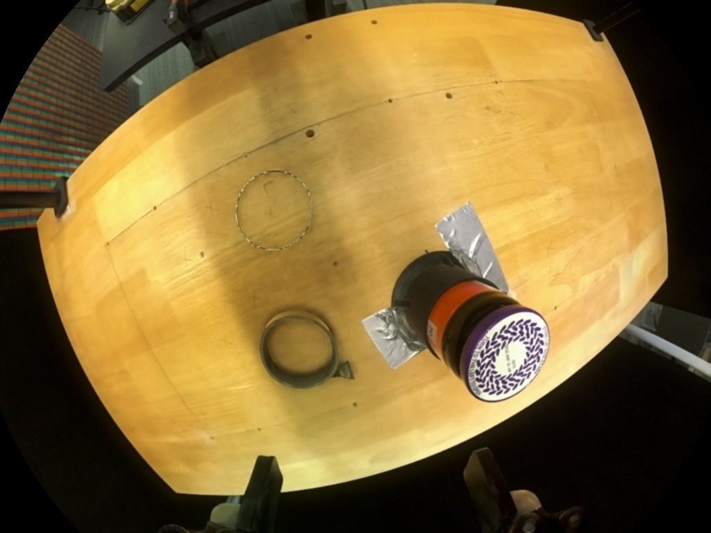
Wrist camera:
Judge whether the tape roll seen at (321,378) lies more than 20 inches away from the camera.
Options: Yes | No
No
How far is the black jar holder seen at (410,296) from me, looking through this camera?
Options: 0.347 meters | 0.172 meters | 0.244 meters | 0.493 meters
0.244 meters
